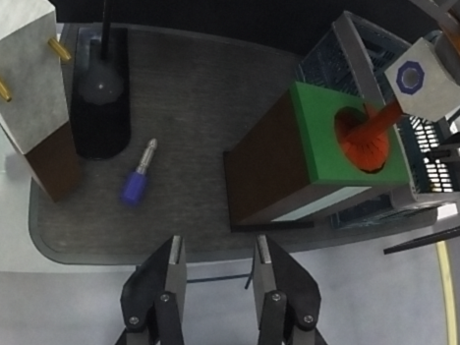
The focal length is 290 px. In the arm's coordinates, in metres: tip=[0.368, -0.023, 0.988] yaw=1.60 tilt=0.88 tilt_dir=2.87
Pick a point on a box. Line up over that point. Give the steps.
Box: at (295, 138)
Going straight down, the gripper lands at: (128, 277)
Error right in the picture ≈ 0.076 m
Error up in the picture ≈ 0.098 m
Picture right, in the arm's axes = (cos(yaw), sin(yaw)) = (cos(1.60), sin(1.60)) = (-0.029, 1.000)
Picture up, in the arm's axes = (-sin(yaw), cos(yaw)) = (-1.000, -0.029)
Move = error right * picture right + error up * picture up = 0.076 * (-0.029, 1.000) + 0.098 * (-1.000, -0.029) = (-0.100, 0.073) m
Target = tip + move = (0.368, -0.023) + (-0.100, 0.073) = (0.268, 0.050) m
Distance to move = sqrt((-0.100)^2 + 0.073^2) = 0.124 m
Lined up before the move (within 0.02 m)? 0.124 >= 0.02, so no
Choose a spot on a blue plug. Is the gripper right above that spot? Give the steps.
Blue plug: at (132, 196)
Going straight down, the gripper lands at: (128, 277)
Error right in the picture ≈ -0.039 m
Error up in the picture ≈ 0.076 m
Picture right, in the arm's axes = (cos(yaw), sin(yaw)) = (cos(1.60), sin(1.60)) = (-0.029, 1.000)
Picture up, in the arm's axes = (-sin(yaw), cos(yaw)) = (-1.000, -0.029)
Move = error right * picture right + error up * picture up = -0.039 * (-0.029, 1.000) + 0.076 * (-1.000, -0.029) = (-0.075, -0.041) m
Target = tip + move = (0.368, -0.023) + (-0.075, -0.041) = (0.293, -0.064) m
Distance to move = sqrt((-0.075)^2 + (-0.041)^2) = 0.085 m
Lined up (within 0.02 m)? 0.085 >= 0.02, so no
